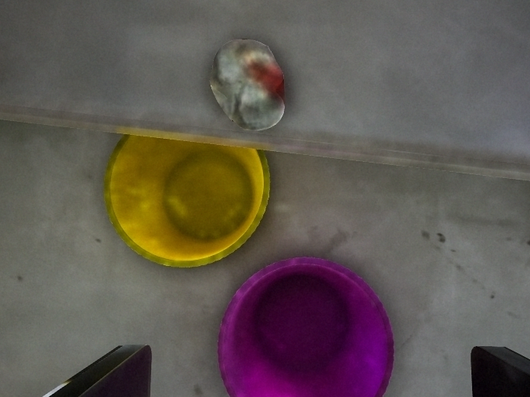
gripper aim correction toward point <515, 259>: Right 9.9 cm, then up 2.5 cm
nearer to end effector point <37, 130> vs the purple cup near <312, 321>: The purple cup near <312, 321>
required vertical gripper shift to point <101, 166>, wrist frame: Up 6.9 cm
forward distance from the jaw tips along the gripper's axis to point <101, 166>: 5.6 cm
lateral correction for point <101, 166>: Left
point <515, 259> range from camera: 14.5 cm
